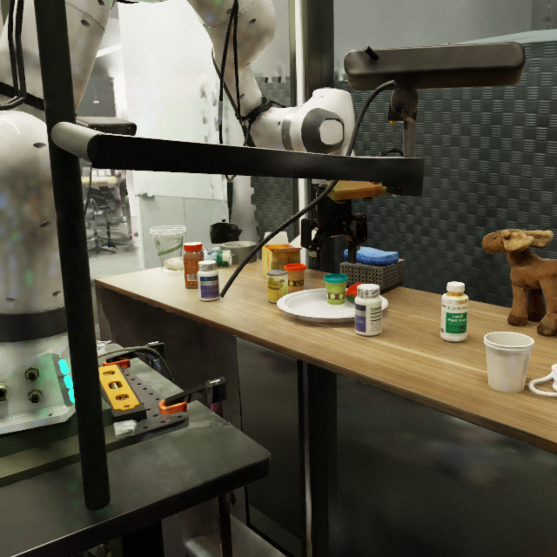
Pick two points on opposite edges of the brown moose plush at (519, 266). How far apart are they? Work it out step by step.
Actual span ≈ 16.8 cm
Edges: (519, 229), (519, 326)
Span in pixels = 326 - 229 = 97 px
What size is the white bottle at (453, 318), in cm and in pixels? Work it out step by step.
Actual span ≈ 8.3 cm
Edges: (453, 342), (455, 292)
Span in pixels = sqrt((455 - 453)^2 + (342 - 292)^2) = 50 px
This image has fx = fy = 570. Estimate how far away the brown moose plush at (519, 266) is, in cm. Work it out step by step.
Depth = focal length * actual span / span in pixels = 570 * 16.8 / 97 = 98.7 cm
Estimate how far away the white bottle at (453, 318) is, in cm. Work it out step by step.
Depth = focal length * actual span / span in pixels = 570 * 8.3 / 50 = 94.6 cm
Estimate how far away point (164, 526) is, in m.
1.68
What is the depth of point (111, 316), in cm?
153.0
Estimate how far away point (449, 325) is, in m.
0.92
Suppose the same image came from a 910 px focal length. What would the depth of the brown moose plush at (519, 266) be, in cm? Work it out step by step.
Depth = focal length * actual span / span in pixels = 910 * 16.8 / 97 = 157.6 cm
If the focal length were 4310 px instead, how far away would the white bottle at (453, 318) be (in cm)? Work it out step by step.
Depth = focal length * actual span / span in pixels = 4310 * 8.3 / 50 = 715.5 cm
